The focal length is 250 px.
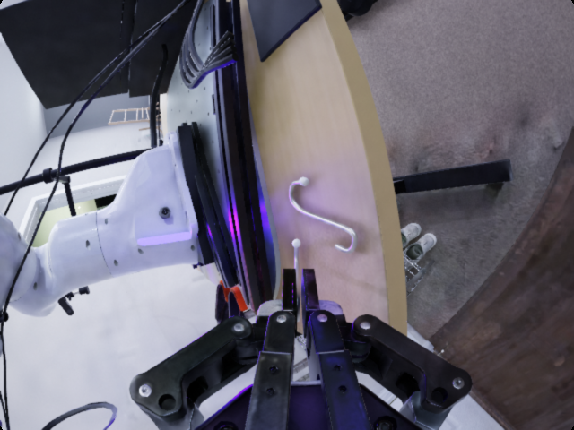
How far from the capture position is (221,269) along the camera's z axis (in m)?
0.316

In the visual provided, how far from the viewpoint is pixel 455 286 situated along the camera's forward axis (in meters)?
0.898

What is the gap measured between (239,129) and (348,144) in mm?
118

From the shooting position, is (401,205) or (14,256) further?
(401,205)

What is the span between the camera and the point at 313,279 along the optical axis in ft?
0.430

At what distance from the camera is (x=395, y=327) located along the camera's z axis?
144 mm

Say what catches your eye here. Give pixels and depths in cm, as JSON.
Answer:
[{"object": "steel hook", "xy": [344, 227], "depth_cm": 15.1}]

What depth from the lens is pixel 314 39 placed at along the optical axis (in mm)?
135

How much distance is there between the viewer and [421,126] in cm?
89.6

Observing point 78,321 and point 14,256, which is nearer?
point 14,256

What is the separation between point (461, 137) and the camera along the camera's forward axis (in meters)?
0.763

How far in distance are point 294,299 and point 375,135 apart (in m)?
0.105

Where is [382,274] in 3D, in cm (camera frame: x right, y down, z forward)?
(5.8, 3.6, 14.0)

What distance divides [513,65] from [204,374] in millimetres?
1112

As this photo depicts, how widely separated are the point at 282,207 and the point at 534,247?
1013 millimetres

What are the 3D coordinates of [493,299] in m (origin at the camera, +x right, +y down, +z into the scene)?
(0.884, 0.362, 0.743)

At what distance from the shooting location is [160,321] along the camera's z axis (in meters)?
0.947

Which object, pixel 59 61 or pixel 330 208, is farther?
pixel 59 61
